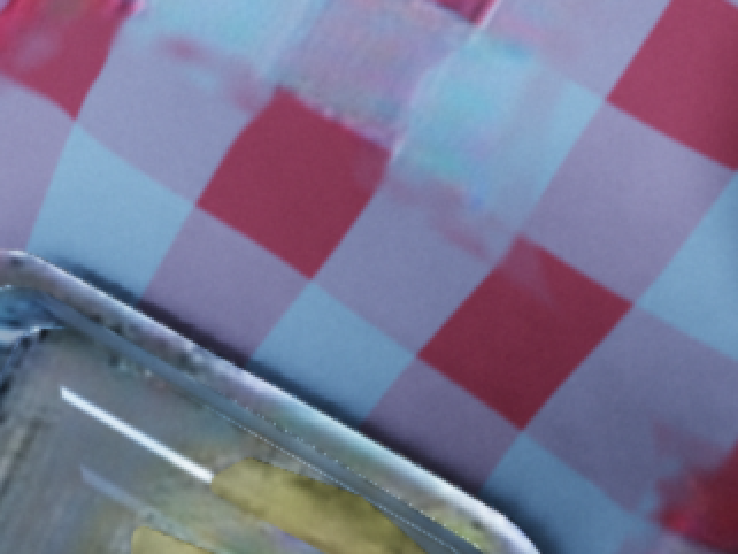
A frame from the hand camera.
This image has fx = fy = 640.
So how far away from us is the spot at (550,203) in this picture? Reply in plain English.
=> The camera is 16.9 cm from the spot at (550,203).
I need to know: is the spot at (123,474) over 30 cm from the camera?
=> No.
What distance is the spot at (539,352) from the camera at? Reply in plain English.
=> 16.5 cm.
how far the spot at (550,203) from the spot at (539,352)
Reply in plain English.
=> roughly 4.0 cm
